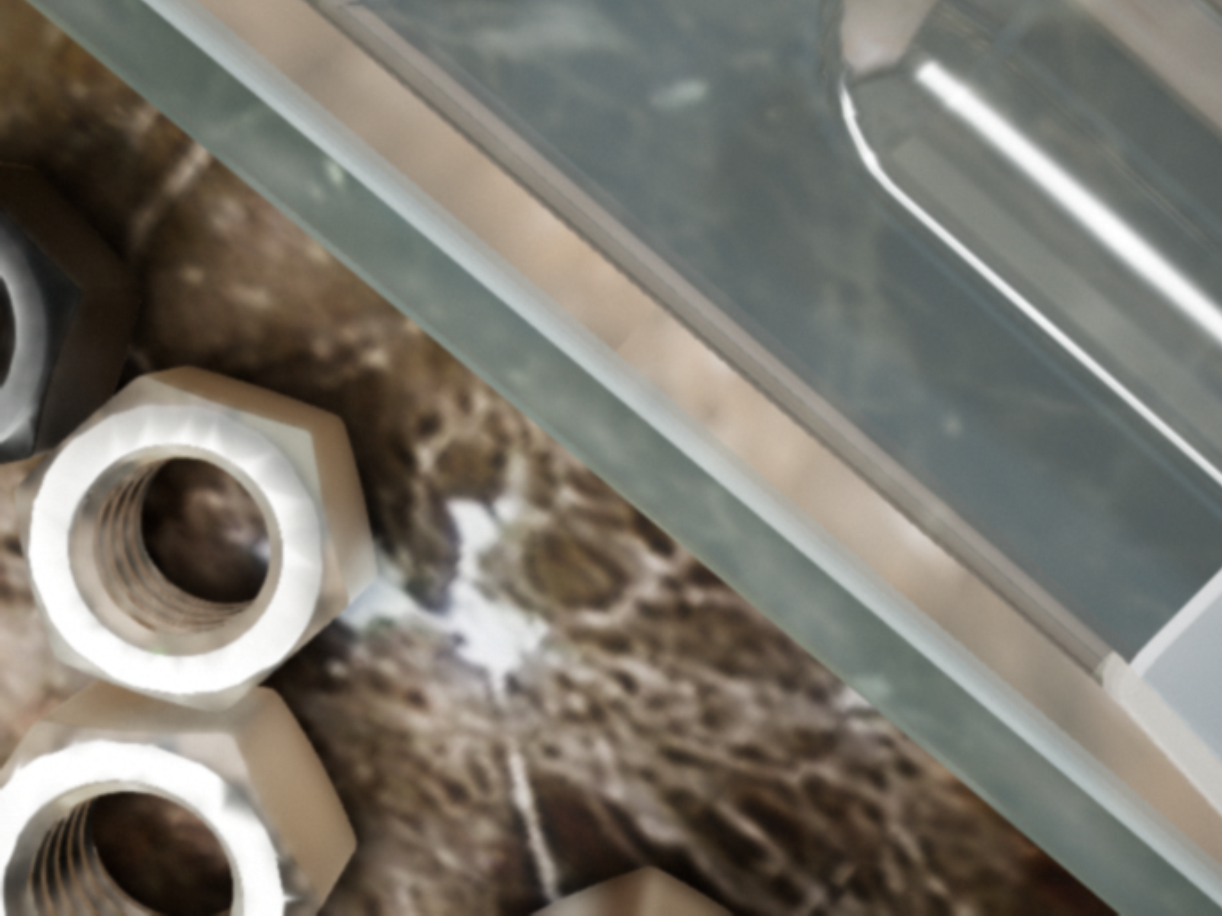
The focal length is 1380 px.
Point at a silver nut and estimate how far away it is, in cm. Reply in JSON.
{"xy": [109, 593], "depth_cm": 9.6}
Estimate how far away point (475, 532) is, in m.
0.105
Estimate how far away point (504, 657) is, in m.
0.106
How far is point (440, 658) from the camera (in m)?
0.106
